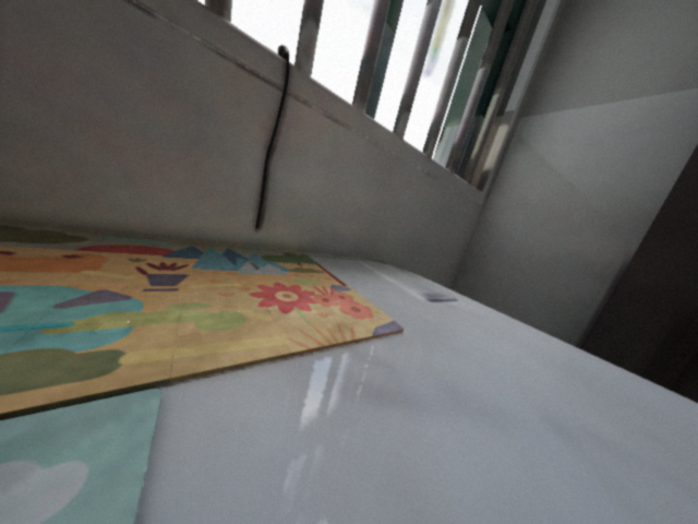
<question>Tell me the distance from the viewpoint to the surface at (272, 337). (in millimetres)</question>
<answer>124</answer>
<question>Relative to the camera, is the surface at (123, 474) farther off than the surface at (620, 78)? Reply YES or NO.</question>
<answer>NO.</answer>
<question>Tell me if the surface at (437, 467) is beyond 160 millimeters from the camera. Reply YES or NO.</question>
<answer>NO.</answer>
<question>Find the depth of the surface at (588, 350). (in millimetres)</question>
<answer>484</answer>
